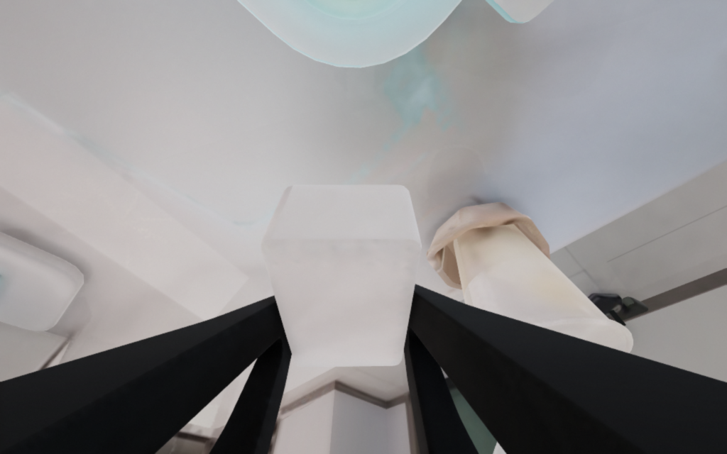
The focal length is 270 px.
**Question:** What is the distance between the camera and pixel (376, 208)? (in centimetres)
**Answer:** 6

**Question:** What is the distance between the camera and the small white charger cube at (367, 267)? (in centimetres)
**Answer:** 6

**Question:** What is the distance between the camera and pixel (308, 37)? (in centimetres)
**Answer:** 8

